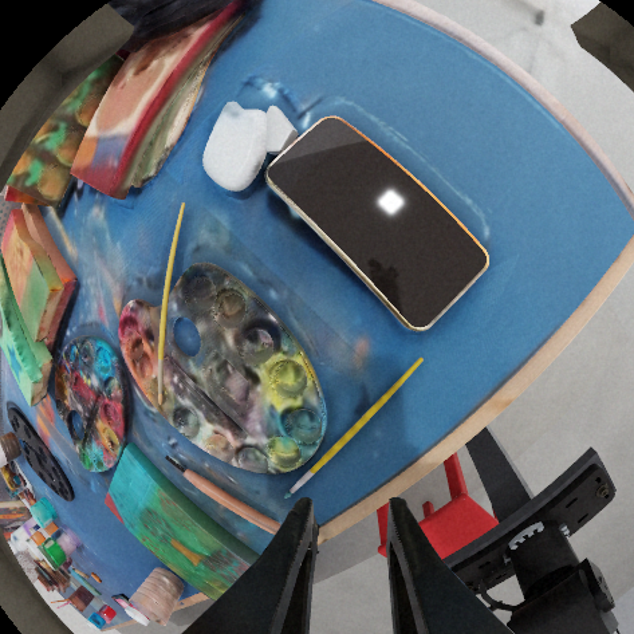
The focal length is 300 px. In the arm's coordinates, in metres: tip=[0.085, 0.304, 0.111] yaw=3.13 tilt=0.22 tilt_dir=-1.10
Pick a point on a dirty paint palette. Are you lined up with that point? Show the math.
Dirty paint palette: pixel (245, 369)
Where the gripper would land: (370, 386)
Offset right in the image ≈ -0.091 m
Offset up in the image ≈ 0.012 m
Image right, in the arm's axes = (cos(yaw), sin(yaw)) = (cos(3.13), sin(3.13)) = (-1.000, 0.012)
Image up, in the arm's axes = (-sin(yaw), cos(yaw)) = (-0.012, -1.000)
Move = offset right * image right + offset up * image up = -0.091 * (-1.000, 0.012) + 0.012 * (-0.012, -1.000) = (0.091, -0.013) m
Goal = tip + move = (0.085, 0.304) + (0.091, -0.013) = (0.176, 0.291) m
Distance to move = sqrt(0.091^2 + (-0.013)^2) = 0.092 m
Lined up (within 0.02 m)? 0.092 >= 0.02, so no
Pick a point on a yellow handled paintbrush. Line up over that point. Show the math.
Yellow handled paintbrush: pixel (308, 473)
Where the gripper would land: (370, 386)
Offset right in the image ≈ -0.048 m
Offset up in the image ≈ -0.078 m
Image right, in the arm's axes = (cos(yaw), sin(yaw)) = (cos(3.13), sin(3.13)) = (-1.000, 0.012)
Image up, in the arm's axes = (-sin(yaw), cos(yaw)) = (-0.012, -1.000)
Move = offset right * image right + offset up * image up = -0.048 * (-1.000, 0.012) + (-0.078) * (-0.012, -1.000) = (0.049, 0.077) m
Goal = tip + move = (0.085, 0.304) + (0.049, 0.077) = (0.134, 0.381) m
Distance to move = sqrt(0.049^2 + 0.077^2) = 0.091 m
Already lined up (within 0.02 m)? 0.091 >= 0.02, so no
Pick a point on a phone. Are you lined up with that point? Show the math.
Phone: pixel (397, 239)
Where the gripper would land: (370, 386)
Offset right in the image ≈ 0.016 m
Offset up in the image ≈ 0.101 m
Image right, in the arm's axes = (cos(yaw), sin(yaw)) = (cos(3.13), sin(3.13)) = (-1.000, 0.012)
Image up, in the arm's axes = (-sin(yaw), cos(yaw)) = (-0.012, -1.000)
Move = offset right * image right + offset up * image up = 0.016 * (-1.000, 0.012) + 0.101 * (-0.012, -1.000) = (-0.017, -0.101) m
Goal = tip + move = (0.085, 0.304) + (-0.017, -0.101) = (0.068, 0.203) m
Distance to move = sqrt((-0.017)^2 + (-0.101)^2) = 0.102 m
Lined up (within 0.02 m)? 0.102 >= 0.02, so no
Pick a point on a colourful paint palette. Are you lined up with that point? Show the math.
Colourful paint palette: pixel (102, 373)
Where the gripper would land: (370, 386)
Offset right in the image ≈ -0.270 m
Offset up in the image ≈ 0.000 m
Image right, in the arm's axes = (cos(yaw), sin(yaw)) = (cos(3.13), sin(3.13)) = (-1.000, 0.012)
Image up, in the arm's axes = (-sin(yaw), cos(yaw)) = (-0.012, -1.000)
Move = offset right * image right + offset up * image up = -0.270 * (-1.000, 0.012) + 0.000 * (-0.012, -1.000) = (0.270, -0.003) m
Goal = tip + move = (0.085, 0.304) + (0.270, -0.003) = (0.355, 0.301) m
Distance to move = sqrt(0.270^2 + (-0.003)^2) = 0.270 m
Lined up (within 0.02 m)? 0.270 >= 0.02, so no
